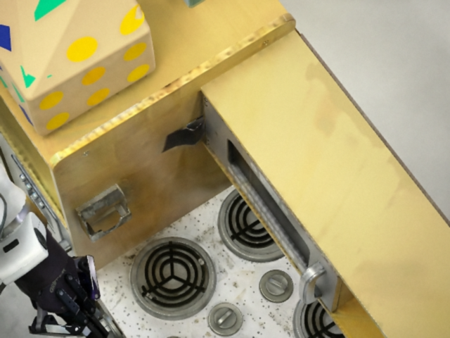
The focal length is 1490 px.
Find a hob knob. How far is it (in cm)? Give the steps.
Pixel: (279, 288)
Opposite edges: (265, 285), (288, 285)
Size in the image = 288 - 265 = 23 px
True size ≈ 3.5 cm
Depth = focal length · true size / size in the image = 1490 · 3.5 / 23 = 226.7 cm
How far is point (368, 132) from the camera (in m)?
1.95
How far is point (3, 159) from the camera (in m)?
2.46
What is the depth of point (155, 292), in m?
2.29
